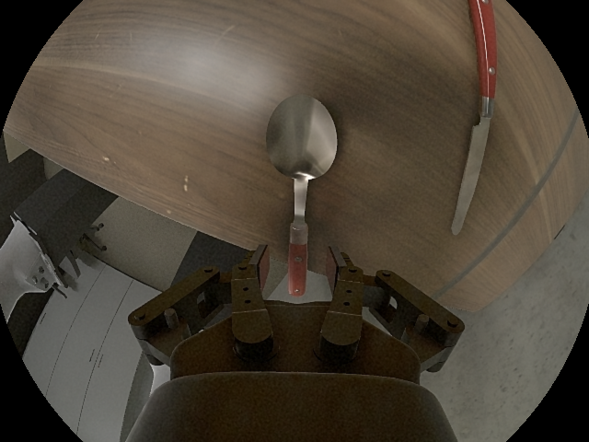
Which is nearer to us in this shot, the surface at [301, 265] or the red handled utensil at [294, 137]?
red handled utensil at [294, 137]
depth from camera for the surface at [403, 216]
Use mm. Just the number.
153
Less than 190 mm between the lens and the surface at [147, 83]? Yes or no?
yes
